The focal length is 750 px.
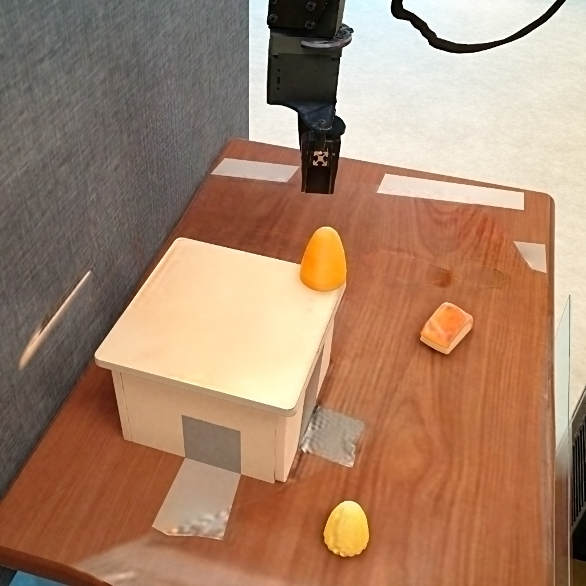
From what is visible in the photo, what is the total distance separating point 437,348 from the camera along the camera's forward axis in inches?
26.03

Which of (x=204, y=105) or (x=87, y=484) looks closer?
(x=87, y=484)

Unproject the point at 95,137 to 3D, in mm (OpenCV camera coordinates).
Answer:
(-155, -122, 590)

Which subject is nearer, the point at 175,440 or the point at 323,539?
the point at 323,539

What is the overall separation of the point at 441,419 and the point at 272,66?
0.31m

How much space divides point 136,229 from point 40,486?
26.1 cm

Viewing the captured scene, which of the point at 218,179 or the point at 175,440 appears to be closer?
the point at 175,440

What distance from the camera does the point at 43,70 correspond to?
499 mm

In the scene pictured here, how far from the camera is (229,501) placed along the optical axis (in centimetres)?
54.4

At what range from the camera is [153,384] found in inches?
20.62

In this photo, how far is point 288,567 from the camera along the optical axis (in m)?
0.51

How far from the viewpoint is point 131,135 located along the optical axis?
0.65 meters

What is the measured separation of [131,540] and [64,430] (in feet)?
0.37

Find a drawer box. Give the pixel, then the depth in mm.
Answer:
(226, 398), 494 mm

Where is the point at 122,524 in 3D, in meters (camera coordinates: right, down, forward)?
(-0.119, 0.162, 0.526)

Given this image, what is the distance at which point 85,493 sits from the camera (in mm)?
544

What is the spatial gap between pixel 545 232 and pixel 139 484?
0.50 meters

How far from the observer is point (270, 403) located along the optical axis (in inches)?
19.16
